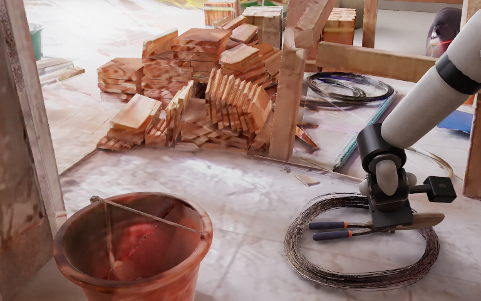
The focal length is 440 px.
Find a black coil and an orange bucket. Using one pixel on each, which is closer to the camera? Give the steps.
Black coil: pixel (322, 81), depth ≈ 182.5 cm
Orange bucket: pixel (148, 237), depth ≈ 79.8 cm
Depths: 79.8 < 182.5
Closer to the camera: orange bucket
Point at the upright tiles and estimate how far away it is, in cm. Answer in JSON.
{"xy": [180, 103], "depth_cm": 125.7}
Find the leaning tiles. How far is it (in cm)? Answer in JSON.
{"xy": [247, 110], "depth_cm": 124.4}
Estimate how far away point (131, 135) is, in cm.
129.0
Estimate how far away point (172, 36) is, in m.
1.597
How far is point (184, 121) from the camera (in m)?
1.296
